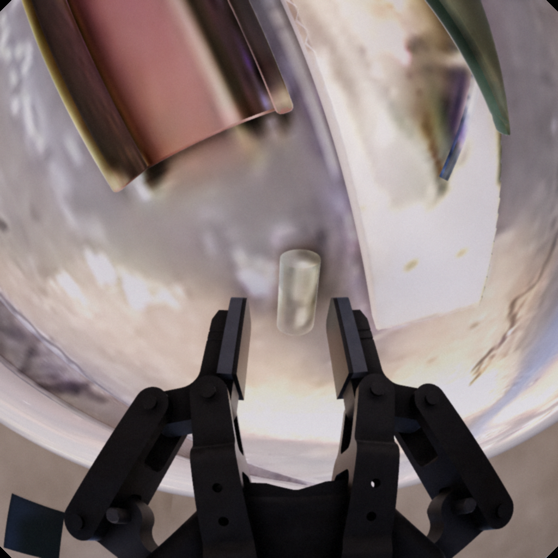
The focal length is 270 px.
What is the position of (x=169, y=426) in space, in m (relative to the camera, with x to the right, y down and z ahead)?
(-0.035, 0.047, 0.071)

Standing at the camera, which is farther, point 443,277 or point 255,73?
point 443,277

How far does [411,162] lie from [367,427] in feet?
0.263

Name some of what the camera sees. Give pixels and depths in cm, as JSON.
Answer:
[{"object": "white plate", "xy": [431, 259], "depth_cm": 9.5}]

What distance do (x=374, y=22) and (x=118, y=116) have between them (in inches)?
3.22

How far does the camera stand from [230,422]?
6.7 centimetres

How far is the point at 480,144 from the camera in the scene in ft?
0.205

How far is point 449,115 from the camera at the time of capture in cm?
5.8

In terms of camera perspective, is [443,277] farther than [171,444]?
Yes

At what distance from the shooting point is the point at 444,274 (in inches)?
3.94

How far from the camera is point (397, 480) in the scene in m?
0.048

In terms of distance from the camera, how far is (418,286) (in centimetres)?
10.4

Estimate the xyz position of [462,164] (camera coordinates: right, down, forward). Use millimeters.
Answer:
(61, -38, 68)

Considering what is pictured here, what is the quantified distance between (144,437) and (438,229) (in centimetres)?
12.0

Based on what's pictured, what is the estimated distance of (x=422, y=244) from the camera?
0.090 metres

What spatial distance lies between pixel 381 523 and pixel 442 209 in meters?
0.097

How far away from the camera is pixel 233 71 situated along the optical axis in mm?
61

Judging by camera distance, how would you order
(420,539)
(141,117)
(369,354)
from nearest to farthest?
(420,539)
(141,117)
(369,354)
